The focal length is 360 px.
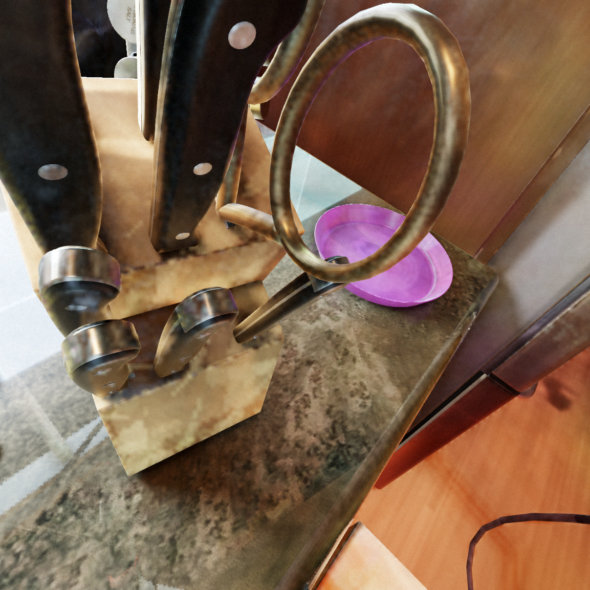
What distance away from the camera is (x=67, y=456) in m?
0.25

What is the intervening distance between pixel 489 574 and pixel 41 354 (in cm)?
136.7

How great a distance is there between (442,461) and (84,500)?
1.32 metres

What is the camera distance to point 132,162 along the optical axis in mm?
149

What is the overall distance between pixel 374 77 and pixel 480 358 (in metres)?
0.50

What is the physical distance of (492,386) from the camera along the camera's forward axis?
0.65 m

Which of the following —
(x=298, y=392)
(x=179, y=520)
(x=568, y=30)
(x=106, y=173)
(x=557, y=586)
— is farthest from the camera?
(x=557, y=586)

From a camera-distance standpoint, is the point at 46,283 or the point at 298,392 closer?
the point at 46,283

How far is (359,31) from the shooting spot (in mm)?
68

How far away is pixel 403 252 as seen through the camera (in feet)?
0.25

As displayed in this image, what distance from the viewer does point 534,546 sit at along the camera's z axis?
3.749 feet

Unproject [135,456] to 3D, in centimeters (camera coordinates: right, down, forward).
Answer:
(-10.0, 10.1, 22.7)

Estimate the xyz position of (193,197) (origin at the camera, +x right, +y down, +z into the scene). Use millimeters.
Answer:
(-31, -30, 110)

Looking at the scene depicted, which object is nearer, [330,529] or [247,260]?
[247,260]

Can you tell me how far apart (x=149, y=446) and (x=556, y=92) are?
0.52 meters

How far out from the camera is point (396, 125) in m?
0.51

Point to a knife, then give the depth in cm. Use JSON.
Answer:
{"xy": [186, 333], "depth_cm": 9.9}

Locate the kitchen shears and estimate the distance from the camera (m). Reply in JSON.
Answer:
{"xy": [390, 21], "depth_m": 0.062}

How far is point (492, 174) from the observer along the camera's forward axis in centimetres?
46.0
